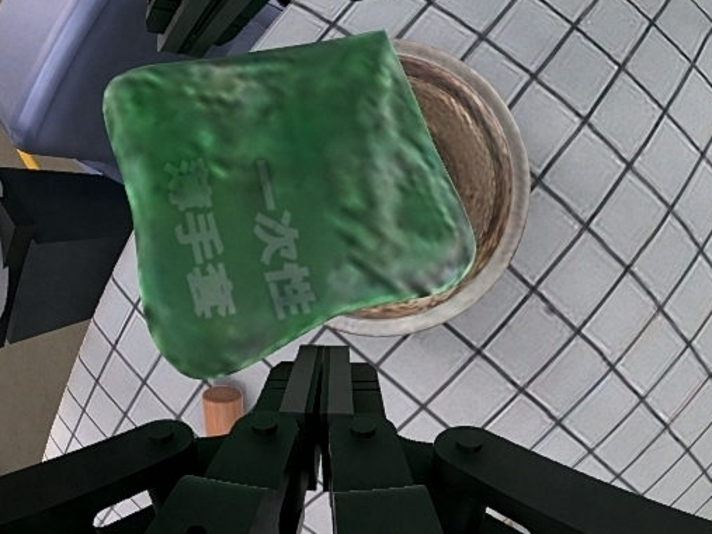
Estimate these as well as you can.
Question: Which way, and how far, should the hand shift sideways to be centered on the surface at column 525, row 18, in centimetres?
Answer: 11.1 centimetres to the right

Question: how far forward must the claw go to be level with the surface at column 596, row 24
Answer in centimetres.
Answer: 10.6 centimetres

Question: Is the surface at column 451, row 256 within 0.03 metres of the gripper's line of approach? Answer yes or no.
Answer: no

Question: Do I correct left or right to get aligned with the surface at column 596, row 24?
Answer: right

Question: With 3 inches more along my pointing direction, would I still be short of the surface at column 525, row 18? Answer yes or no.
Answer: yes

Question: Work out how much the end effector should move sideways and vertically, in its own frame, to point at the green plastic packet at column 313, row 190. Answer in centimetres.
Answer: 0.3 centimetres to the left, then 5.2 centimetres up

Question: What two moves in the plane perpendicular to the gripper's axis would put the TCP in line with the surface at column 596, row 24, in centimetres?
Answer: 15.7 centimetres to the right, then 15.8 centimetres up

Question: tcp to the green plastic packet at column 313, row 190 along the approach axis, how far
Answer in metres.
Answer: 0.007 metres

